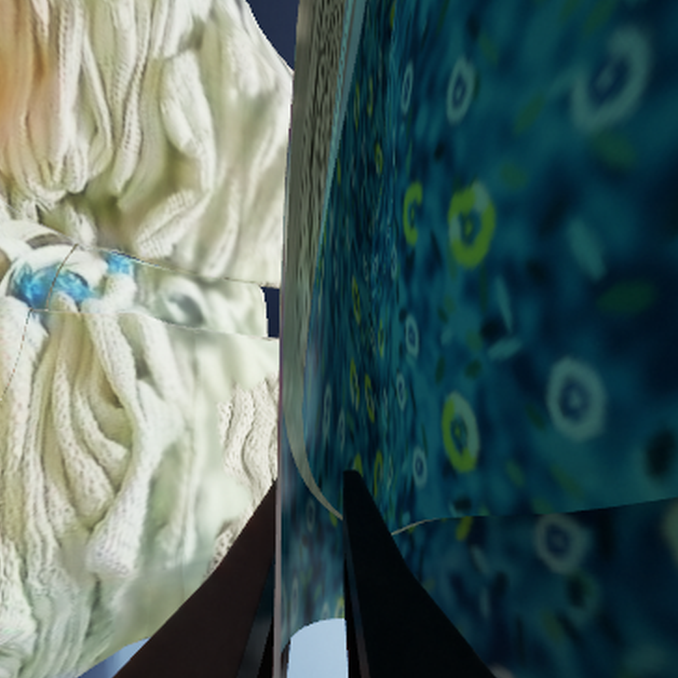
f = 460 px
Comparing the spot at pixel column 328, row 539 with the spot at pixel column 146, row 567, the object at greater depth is the spot at pixel column 146, row 567.
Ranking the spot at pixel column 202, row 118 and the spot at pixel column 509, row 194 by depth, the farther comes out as the spot at pixel column 202, row 118.
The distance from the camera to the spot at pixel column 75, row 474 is 467 millimeters.
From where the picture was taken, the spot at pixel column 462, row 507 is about 104 millimeters away.
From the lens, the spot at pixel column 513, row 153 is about 83 millimeters away.
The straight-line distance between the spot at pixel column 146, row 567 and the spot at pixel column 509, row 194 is 524 millimeters.
